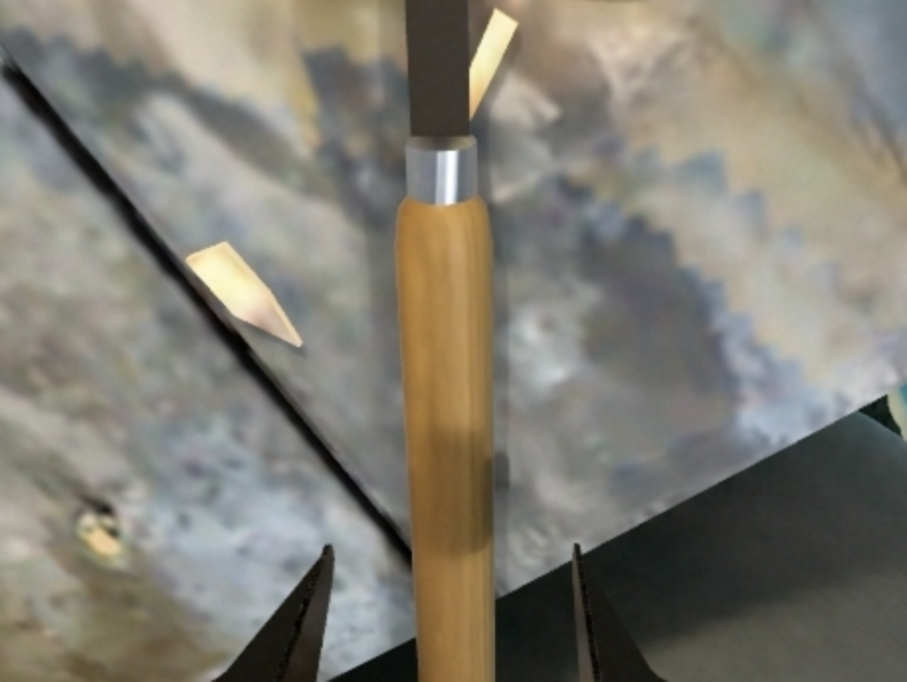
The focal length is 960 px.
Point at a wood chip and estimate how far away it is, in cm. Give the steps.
Position in the image: (236, 284)
Opposite edges: (204, 250), (285, 340)
Apparent size = sqrt((285 - 204)^2 + (340 - 250)^2) = 121 px
Real size: about 1.6 cm
Distance from the camera = focal length * real size / apparent size = 960 * 1.6 / 121 = 12.7 cm
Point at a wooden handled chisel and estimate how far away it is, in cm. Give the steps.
Position in the image: (430, 232)
Opposite edges: (400, 325), (492, 324)
Apparent size = sqrt((492 - 400)^2 + (325 - 324)^2) = 92 px
Real size: about 1.2 cm
Distance from the camera = focal length * real size / apparent size = 960 * 1.2 / 92 = 12.5 cm
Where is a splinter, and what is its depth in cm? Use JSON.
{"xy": [503, 24], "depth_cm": 11.2}
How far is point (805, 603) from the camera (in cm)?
25.5
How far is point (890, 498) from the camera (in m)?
0.31
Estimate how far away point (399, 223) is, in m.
0.12
